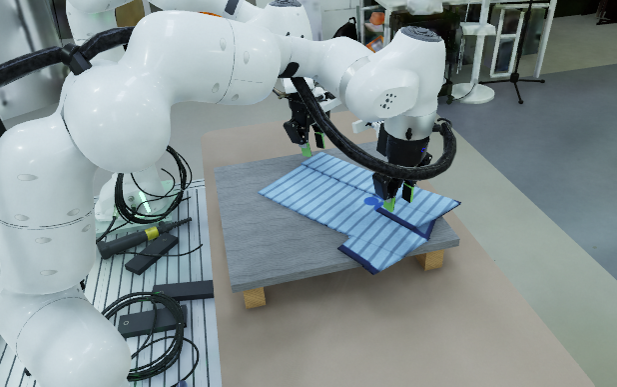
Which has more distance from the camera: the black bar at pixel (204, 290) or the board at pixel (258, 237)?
the black bar
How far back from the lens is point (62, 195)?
56.0cm
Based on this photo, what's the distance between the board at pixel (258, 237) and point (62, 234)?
47.7cm
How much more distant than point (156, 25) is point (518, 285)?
164.0cm
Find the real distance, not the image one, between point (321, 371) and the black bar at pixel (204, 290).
46.2cm
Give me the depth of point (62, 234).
57.8cm
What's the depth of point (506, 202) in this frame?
272.9cm
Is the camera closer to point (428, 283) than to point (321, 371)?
no
